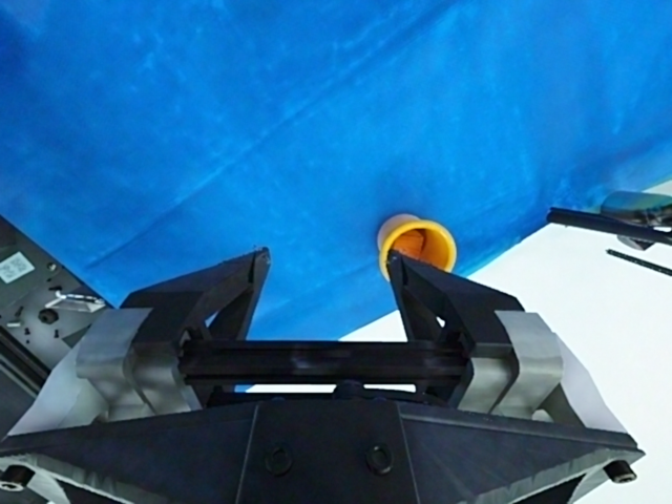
**Estimate how far the bracket sits to the left or right of the gripper tips.**
left 229 mm

**What's the left-right separation from the fingertips to the point at x=590, y=200?**
right 254 mm

**Could you estimate how far the point at x=112, y=269 is from the fingertips of the gripper?**
225 mm

**Distance from the end of the fingers to the point at x=303, y=309, please.**
159 mm

**Please estimate how far the bracket lies ahead of the gripper tips along its pointing axis.**
63 mm

